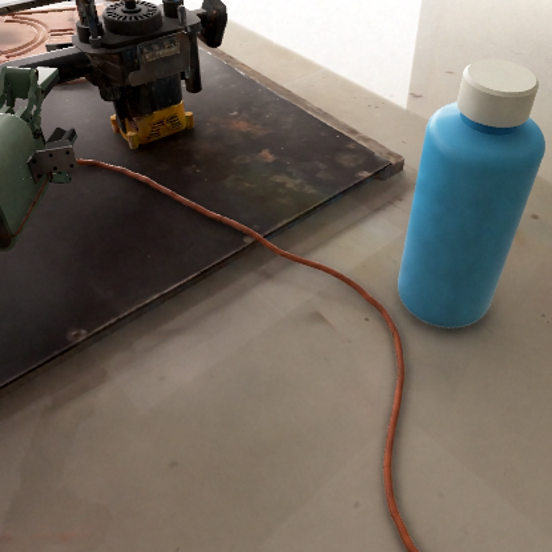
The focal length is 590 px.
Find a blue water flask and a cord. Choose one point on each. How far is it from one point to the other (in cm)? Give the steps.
Blue water flask: pixel (458, 281), depth ≈ 61.7 cm
Cord: pixel (260, 238), depth ≈ 72.2 cm
Difference across the image ≈ 22.7 cm
Depth difference = 72.2 - 61.7 = 10.5 cm
Total distance = √(difference across the image² + depth difference²) = √(22.7² + 10.5²) = 25.0 cm
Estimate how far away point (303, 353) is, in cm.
64.4
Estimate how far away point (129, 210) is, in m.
0.76
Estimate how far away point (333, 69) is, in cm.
112.0
